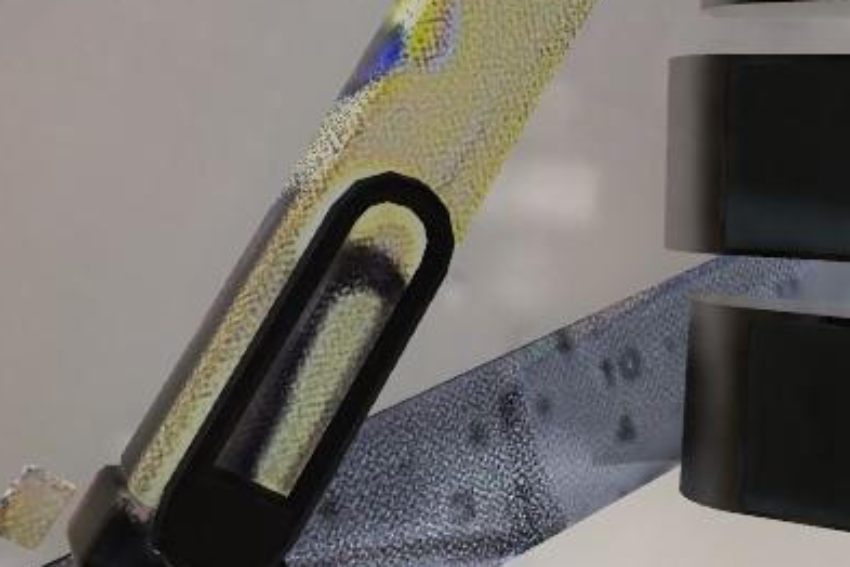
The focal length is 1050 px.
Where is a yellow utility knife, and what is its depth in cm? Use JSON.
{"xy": [219, 440], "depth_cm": 10.0}
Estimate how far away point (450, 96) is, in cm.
11.3
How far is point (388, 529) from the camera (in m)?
0.127
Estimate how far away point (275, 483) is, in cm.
10.7
